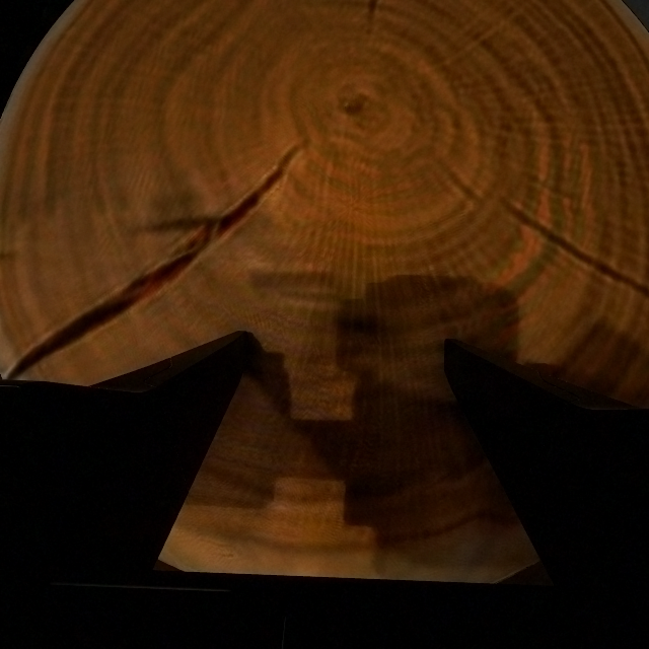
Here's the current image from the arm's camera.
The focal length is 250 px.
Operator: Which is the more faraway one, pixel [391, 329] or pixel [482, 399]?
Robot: Pixel [391, 329].
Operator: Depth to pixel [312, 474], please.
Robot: 104 mm.
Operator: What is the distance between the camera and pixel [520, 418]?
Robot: 69 mm.
